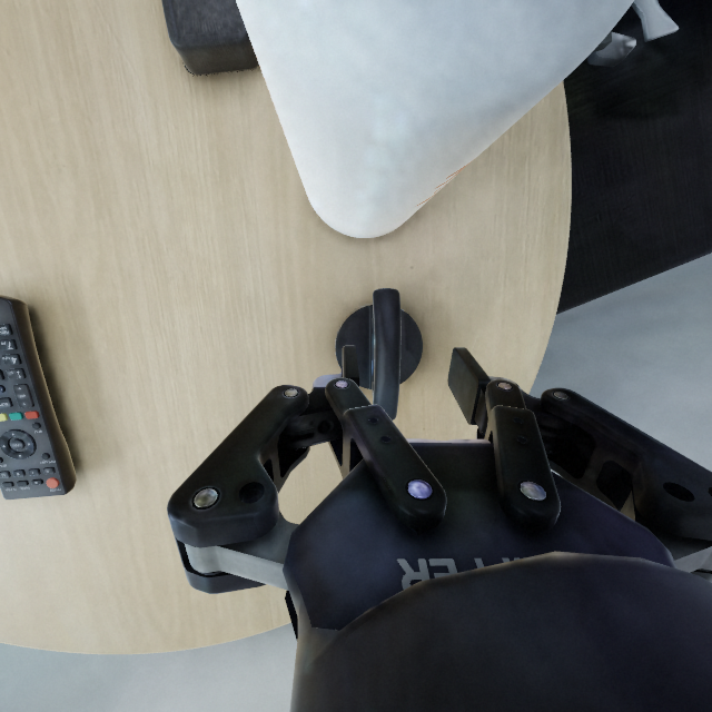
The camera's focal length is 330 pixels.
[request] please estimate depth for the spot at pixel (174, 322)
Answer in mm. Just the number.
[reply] 262
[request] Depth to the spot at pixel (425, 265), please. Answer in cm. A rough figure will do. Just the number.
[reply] 26
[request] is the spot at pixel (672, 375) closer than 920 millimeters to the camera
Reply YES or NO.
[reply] YES
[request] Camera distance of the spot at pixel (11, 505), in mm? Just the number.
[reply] 290
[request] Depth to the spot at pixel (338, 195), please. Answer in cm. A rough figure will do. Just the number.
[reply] 14
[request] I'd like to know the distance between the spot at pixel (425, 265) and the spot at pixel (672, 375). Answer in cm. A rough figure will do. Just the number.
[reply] 49
